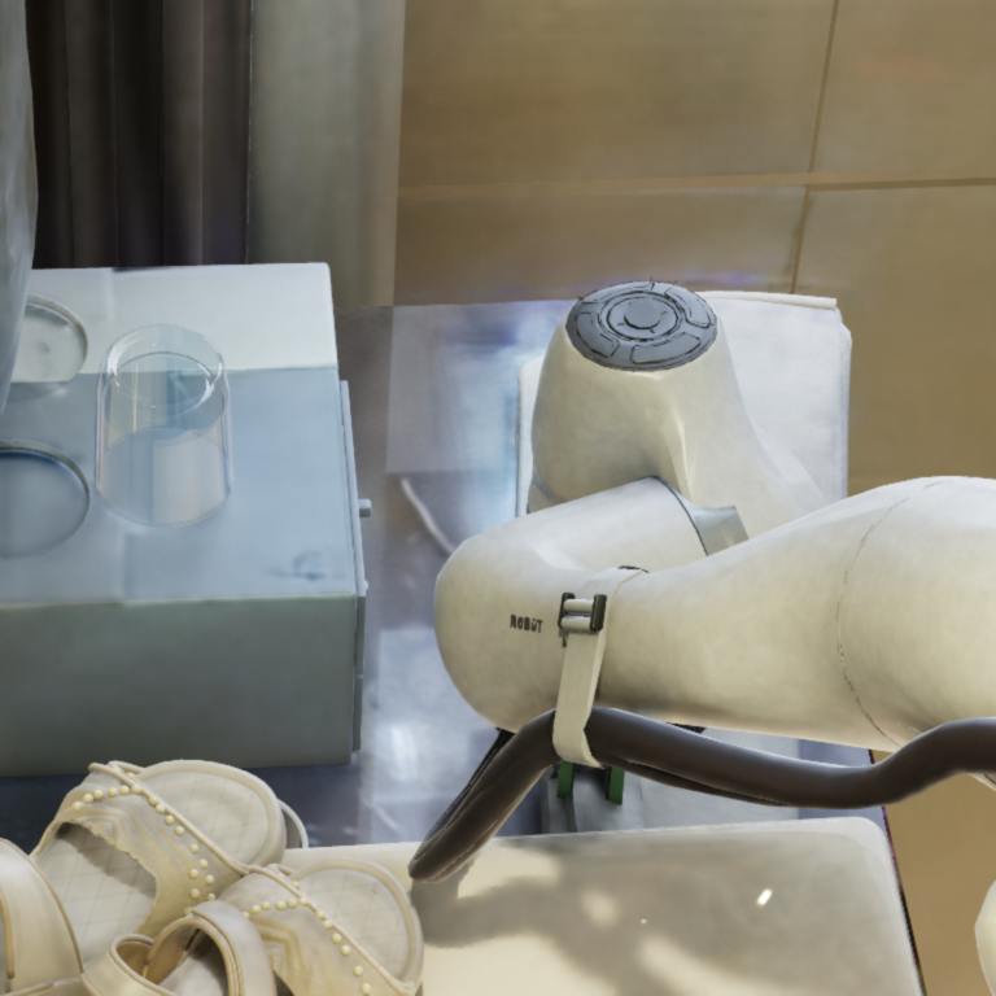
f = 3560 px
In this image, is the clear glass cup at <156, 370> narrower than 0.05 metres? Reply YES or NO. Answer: NO
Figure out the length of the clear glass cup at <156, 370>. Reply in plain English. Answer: The estimated length of the clear glass cup at <156, 370> is 0.11 metres.
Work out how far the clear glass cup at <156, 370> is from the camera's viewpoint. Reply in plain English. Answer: The distance between the camera and the clear glass cup at <156, 370> comes out to 1.80 metres.
